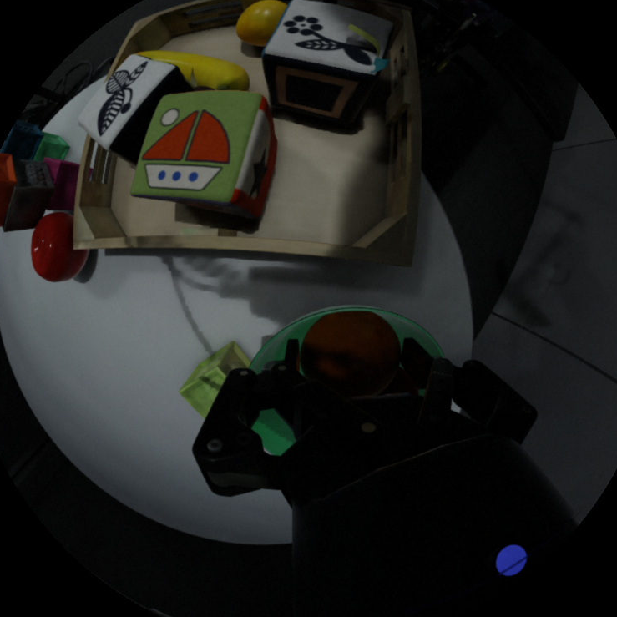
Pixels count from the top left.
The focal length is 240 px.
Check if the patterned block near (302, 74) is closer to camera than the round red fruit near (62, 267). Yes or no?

Yes

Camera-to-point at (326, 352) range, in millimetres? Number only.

144

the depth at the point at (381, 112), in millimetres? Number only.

163

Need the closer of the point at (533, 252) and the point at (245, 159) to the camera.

point at (245, 159)

